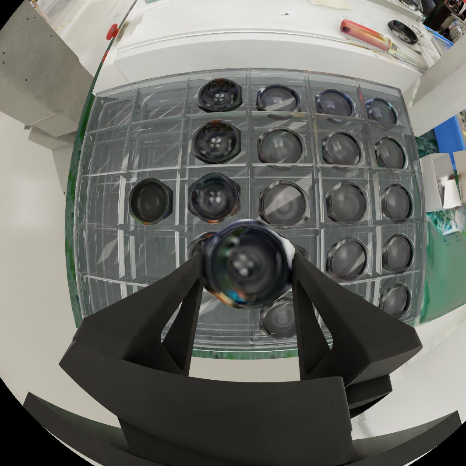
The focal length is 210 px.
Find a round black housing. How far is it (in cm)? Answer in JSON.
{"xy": [211, 138], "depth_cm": 21.6}
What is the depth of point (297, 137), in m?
0.216
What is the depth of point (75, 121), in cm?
38.8
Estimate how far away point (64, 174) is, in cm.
63.7
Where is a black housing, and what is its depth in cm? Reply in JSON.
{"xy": [234, 261], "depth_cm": 11.5}
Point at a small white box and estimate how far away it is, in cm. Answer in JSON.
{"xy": [439, 171], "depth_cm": 29.6}
